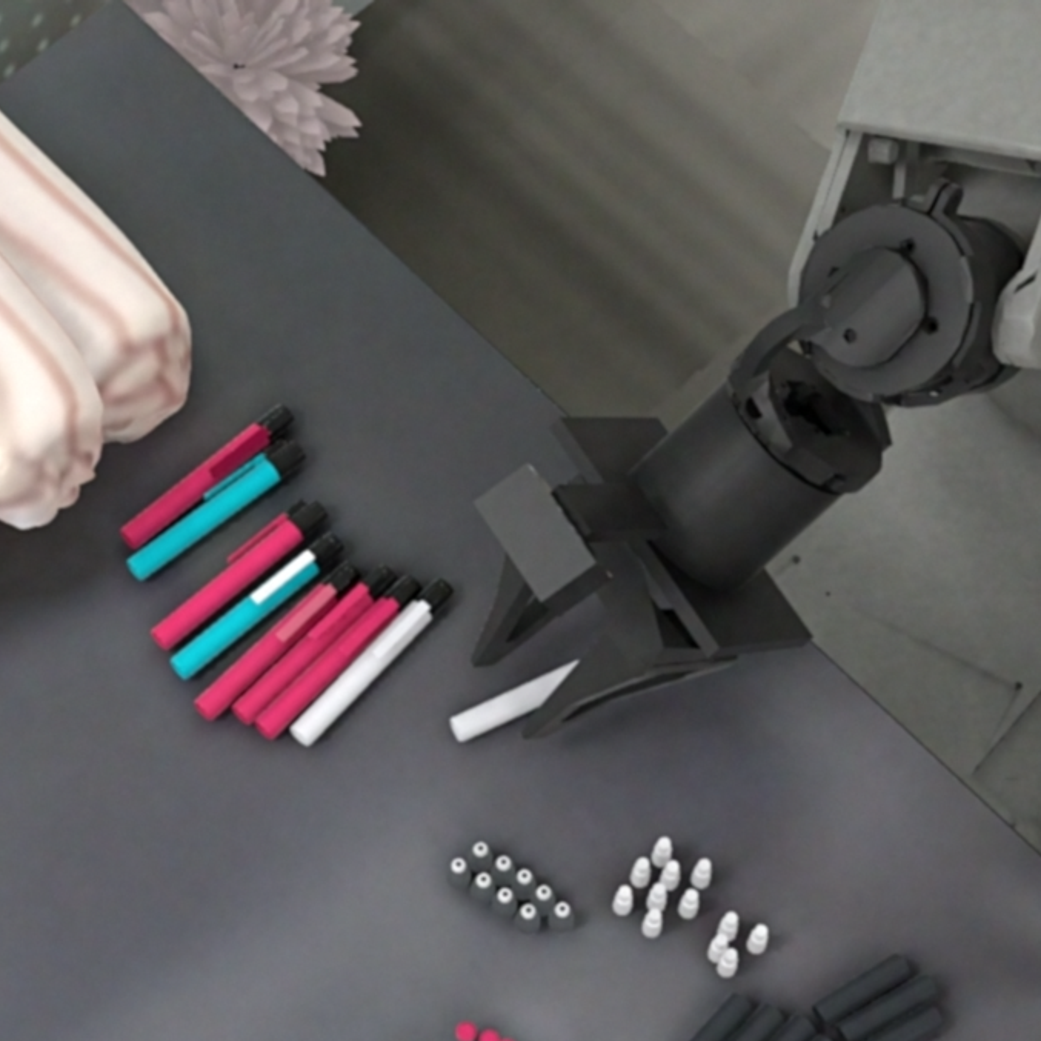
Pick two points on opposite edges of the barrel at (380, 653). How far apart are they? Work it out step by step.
Actual size: about 8.4 cm
Endpoints: (297, 739), (448, 583)
Size in the image = sqrt((448 - 297)^2 + (739 - 583)^2) = 217 px
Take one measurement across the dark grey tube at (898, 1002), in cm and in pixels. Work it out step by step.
Actual size: about 3.8 cm
Endpoints: (839, 1036), (933, 983)
Size in the image = sqrt((933 - 839)^2 + (1036 - 983)^2) = 108 px
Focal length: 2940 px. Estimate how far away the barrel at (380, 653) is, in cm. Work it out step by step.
Distance = focal length * actual size / size in the image = 2940 * 8.4 / 217 = 113.8 cm
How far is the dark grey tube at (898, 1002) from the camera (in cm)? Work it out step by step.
Distance = focal length * actual size / size in the image = 2940 * 3.8 / 108 = 103.4 cm
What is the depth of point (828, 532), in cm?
153.4
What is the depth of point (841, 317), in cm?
95.3
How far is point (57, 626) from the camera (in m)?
1.134
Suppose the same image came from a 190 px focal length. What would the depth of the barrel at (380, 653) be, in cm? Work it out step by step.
Distance = focal length * actual size / size in the image = 190 * 8.4 / 217 = 7.4 cm
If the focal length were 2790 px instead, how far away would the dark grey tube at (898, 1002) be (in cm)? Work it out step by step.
Distance = focal length * actual size / size in the image = 2790 * 3.8 / 108 = 98.2 cm
